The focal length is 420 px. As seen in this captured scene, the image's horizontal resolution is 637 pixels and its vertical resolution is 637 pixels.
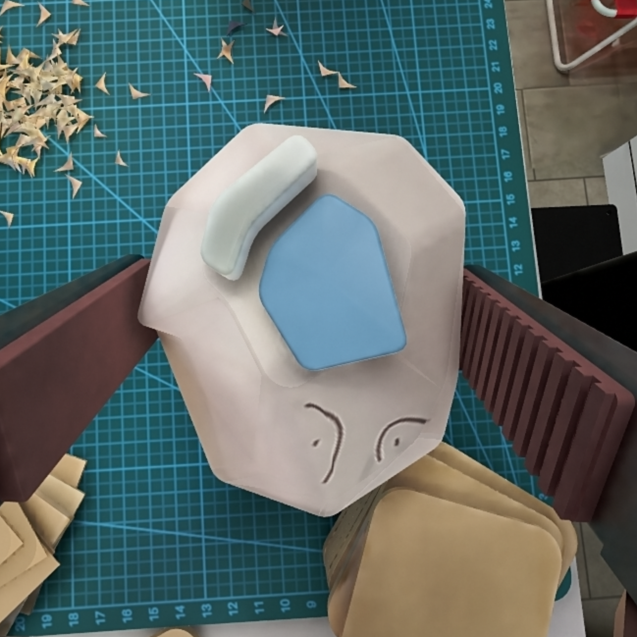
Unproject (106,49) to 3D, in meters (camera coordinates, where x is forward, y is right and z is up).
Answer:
(0.180, -0.093, 0.117)

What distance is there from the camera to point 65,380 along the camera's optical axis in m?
0.062

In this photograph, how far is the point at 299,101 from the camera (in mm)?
183

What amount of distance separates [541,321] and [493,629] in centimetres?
11.2

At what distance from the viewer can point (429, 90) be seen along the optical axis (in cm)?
18.6

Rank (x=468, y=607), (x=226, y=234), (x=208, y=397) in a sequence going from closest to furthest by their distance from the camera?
(x=226, y=234)
(x=208, y=397)
(x=468, y=607)

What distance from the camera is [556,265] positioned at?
977 mm

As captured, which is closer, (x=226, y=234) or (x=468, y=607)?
(x=226, y=234)

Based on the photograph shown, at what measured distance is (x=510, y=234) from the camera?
0.182m

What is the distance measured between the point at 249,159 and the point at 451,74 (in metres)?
0.153

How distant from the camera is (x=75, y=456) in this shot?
0.160 m

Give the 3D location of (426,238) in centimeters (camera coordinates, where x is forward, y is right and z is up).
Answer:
(7.7, 1.9, 1.5)

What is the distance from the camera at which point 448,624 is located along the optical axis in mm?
128

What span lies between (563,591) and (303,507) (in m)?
0.140

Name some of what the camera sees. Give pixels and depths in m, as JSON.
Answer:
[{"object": "whitish faceted block", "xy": [360, 320], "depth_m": 0.067}]

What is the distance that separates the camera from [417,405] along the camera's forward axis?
0.087m

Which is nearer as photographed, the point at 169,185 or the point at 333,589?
the point at 333,589

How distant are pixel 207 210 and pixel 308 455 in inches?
1.95
